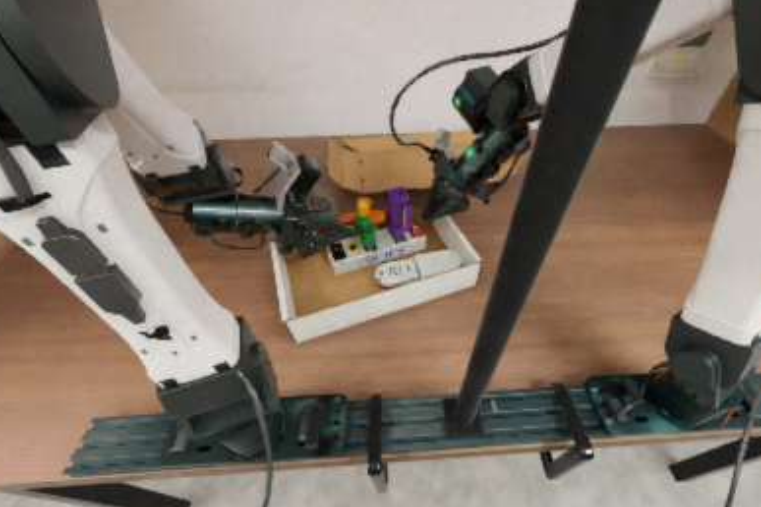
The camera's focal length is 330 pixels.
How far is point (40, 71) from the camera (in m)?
0.129
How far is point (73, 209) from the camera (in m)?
0.165
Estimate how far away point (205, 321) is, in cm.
25.6
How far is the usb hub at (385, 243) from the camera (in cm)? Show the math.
Real size: about 16.8 cm
Edges: (330, 260), (422, 232)
Size in the image = sqrt((422 - 330)^2 + (260 - 232)^2) = 96 px
Depth = focal length * real size / size in the image = 330 * 16.8 / 96 = 57.8 cm
